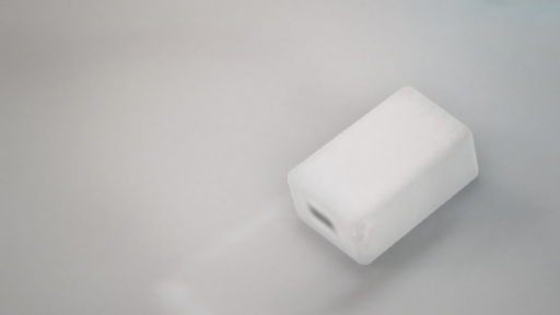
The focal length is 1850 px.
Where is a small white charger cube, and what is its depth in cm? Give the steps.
Location: (418, 164)
Opposite edges: (314, 229), (453, 118)
Apparent size = √((453 − 314)² + (229 − 118)²) = 178 px
Real size ≈ 5.8 cm
Distance = focal length × real size ÷ apparent size = 1850 × 5.8 ÷ 178 = 60.3 cm
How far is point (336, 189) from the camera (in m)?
0.590
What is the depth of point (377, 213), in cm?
58.4
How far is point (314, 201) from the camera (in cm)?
59.2
